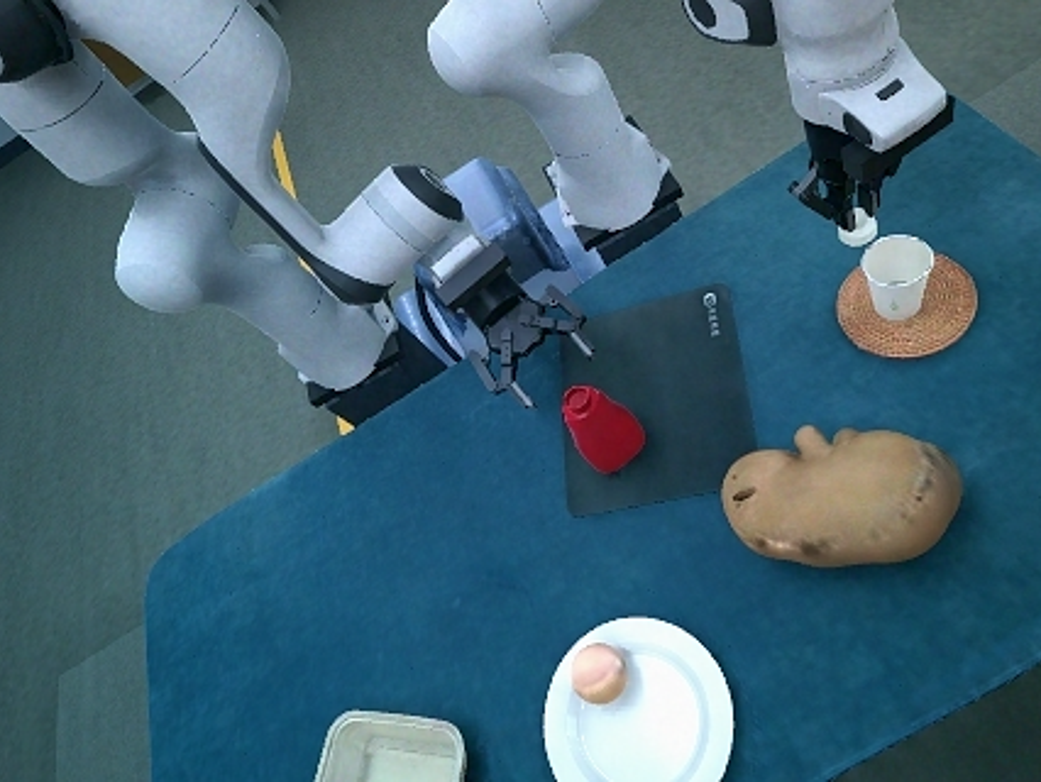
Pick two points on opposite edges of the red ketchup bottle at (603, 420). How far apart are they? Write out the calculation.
Actual span ≈ 7.3 cm
Endpoints: (576, 448), (620, 404)
Span in pixels = √((620 − 576)² + (448 − 404)²) = 62 px
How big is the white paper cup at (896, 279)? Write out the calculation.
Actual span ≈ 9.9 cm
Endpoints: (896, 234), (896, 320)
Span in pixels = 320 − 234 = 86 px
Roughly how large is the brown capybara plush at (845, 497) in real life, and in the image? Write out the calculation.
Actual span ≈ 22.6 cm
Endpoints: (721, 490), (959, 505)
Span in pixels = √((959 − 721)² + (505 − 490)²) = 238 px
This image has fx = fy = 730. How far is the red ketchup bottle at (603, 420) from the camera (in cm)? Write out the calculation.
Depth = focal length × actual span / span in pixels = 730 × 7.3 / 62 = 86.0 cm
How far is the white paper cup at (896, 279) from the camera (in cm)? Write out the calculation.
Depth = focal length × actual span / span in pixels = 730 × 9.9 / 86 = 84.0 cm
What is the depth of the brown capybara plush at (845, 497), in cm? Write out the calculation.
Depth = focal length × actual span / span in pixels = 730 × 22.6 / 238 = 69.3 cm
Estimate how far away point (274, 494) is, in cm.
111.9
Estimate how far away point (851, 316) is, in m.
0.894
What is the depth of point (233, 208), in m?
0.935
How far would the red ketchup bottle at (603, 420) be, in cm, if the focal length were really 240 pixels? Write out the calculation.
Depth = focal length × actual span / span in pixels = 240 × 7.3 / 62 = 28.3 cm
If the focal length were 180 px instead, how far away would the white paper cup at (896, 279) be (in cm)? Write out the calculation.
Depth = focal length × actual span / span in pixels = 180 × 9.9 / 86 = 20.7 cm
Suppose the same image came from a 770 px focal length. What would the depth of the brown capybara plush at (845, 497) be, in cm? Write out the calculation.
Depth = focal length × actual span / span in pixels = 770 × 22.6 / 238 = 73.1 cm
